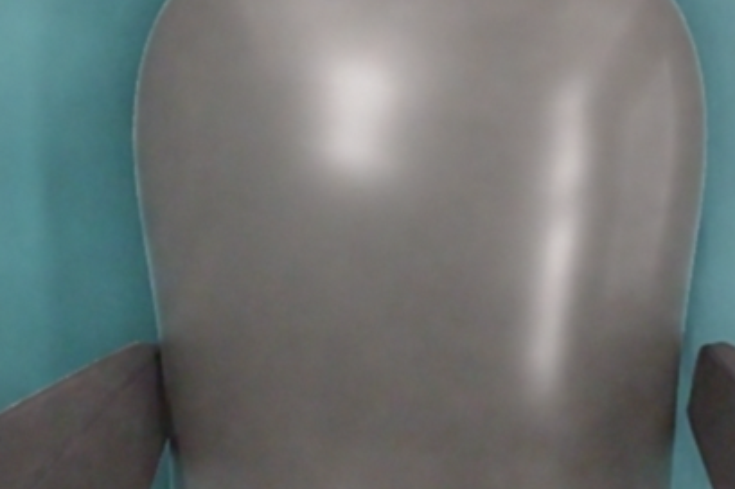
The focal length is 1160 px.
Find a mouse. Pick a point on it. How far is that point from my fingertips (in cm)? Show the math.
Where the fingertips would meet: at (422, 375), depth ≈ 13.3 cm
Mouse: at (455, 198), depth ≈ 11.2 cm
Ahead = object depth - fingertip depth = 11.2 - 13.3 = -2.1 cm
Right of the fingertips ≈ 0.3 cm
Down from the fingertips ≈ -1.9 cm
Distance = √(ahead² + right² + down²) = √((-2.1)² + 0.3² + (-1.9)²) = 2.8 cm
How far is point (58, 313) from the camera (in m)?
0.154
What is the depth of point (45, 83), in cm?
14.5
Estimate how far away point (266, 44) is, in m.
0.115
